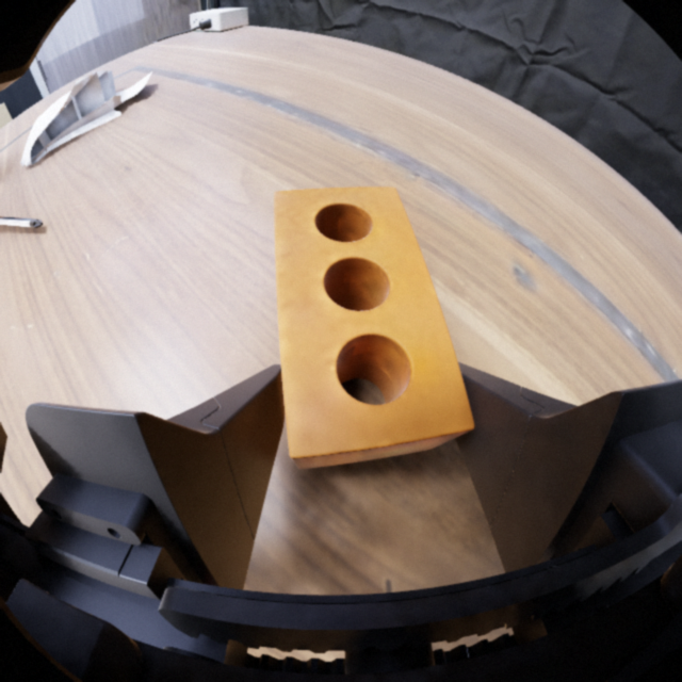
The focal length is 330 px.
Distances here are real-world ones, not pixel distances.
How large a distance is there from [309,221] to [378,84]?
274 mm

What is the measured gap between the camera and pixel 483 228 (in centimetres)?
17.2

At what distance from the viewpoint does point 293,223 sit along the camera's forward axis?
4.32 inches

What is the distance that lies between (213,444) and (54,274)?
0.180m

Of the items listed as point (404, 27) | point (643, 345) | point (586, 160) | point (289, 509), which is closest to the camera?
point (289, 509)

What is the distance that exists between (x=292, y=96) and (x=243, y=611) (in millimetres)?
331

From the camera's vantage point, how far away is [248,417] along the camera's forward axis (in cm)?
7.3

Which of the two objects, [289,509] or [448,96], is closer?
[289,509]

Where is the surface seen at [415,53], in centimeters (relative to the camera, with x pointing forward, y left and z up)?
(39.2, -12.4, 48.0)

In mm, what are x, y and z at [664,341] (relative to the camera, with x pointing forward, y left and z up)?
(150, -225, 0)

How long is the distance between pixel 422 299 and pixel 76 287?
176 millimetres

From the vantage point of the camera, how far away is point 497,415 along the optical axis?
0.071 metres

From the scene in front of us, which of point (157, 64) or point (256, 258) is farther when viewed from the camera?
point (157, 64)

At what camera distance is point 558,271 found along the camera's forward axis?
16.4 centimetres

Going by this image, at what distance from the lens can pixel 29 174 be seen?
19.4 centimetres

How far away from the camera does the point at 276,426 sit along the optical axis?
3.67 inches

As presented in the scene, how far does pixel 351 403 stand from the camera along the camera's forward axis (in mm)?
83
